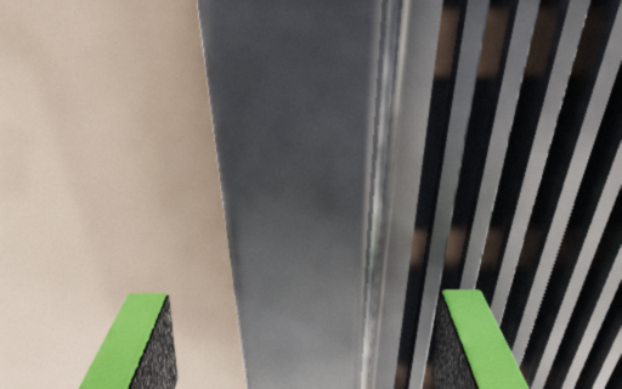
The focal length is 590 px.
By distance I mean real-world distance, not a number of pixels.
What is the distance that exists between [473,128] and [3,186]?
0.12 metres

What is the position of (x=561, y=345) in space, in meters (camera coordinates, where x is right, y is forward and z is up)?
(0.066, 0.155, -0.040)

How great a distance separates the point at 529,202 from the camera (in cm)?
11.9

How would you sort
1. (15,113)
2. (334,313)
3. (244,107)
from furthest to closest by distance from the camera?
(15,113)
(334,313)
(244,107)

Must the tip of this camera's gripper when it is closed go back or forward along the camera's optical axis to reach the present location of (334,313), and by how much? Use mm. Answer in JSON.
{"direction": "back", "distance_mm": 20}

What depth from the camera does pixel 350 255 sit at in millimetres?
104

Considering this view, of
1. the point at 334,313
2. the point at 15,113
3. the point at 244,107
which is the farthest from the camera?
the point at 15,113

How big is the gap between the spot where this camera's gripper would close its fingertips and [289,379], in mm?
13

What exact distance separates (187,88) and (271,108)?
0.05 metres

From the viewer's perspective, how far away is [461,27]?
0.10m

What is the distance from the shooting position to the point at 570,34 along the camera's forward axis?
98mm

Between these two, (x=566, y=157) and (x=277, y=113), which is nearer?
(x=277, y=113)

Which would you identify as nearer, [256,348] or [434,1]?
[434,1]

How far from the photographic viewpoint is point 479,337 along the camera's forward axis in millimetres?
109

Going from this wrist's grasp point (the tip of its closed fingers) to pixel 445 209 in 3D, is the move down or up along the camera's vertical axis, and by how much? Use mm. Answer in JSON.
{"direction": "up", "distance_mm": 26}

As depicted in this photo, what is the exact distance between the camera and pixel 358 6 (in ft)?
0.25

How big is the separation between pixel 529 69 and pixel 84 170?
0.342 feet

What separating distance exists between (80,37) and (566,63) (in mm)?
96

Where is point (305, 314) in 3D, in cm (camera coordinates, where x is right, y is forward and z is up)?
(-0.1, 11.3, -2.3)

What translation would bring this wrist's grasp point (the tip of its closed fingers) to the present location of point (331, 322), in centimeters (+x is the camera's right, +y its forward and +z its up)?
(0.5, -1.8, 0.5)

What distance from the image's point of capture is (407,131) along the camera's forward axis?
10.9 cm

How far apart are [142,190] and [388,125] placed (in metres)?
0.07

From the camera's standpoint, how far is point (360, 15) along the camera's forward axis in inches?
3.06

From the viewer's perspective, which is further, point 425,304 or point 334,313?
point 425,304

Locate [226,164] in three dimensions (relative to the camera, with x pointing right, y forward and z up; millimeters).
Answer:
(-13, 92, 5)

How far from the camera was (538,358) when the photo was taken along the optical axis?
0.495 feet

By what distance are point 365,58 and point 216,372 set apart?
0.14 meters
